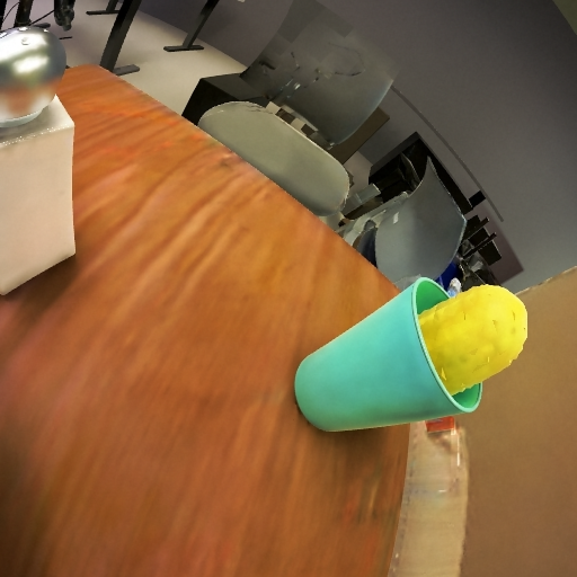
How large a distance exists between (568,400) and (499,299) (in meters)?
0.12

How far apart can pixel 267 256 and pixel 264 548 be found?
0.14 meters

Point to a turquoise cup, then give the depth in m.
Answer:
(400, 366), 0.077 m

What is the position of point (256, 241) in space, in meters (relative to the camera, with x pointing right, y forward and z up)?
(-0.017, 0.154, 0.025)

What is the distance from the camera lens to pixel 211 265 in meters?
0.13

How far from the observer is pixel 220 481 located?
0.08m

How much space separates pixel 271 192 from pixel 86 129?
125 mm

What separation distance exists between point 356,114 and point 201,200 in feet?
3.19

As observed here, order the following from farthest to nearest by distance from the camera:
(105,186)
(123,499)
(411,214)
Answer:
(411,214), (105,186), (123,499)

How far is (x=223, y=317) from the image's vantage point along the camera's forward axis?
119 millimetres

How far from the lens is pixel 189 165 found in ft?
0.50

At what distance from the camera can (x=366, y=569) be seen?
88 millimetres

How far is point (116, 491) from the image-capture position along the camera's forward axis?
0.06m

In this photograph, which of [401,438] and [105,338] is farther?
[401,438]

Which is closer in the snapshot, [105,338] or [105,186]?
[105,338]

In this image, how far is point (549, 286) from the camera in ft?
0.50

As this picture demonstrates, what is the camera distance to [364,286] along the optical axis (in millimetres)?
197

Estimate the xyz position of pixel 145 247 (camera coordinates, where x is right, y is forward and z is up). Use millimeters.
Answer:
(-60, 111, 17)
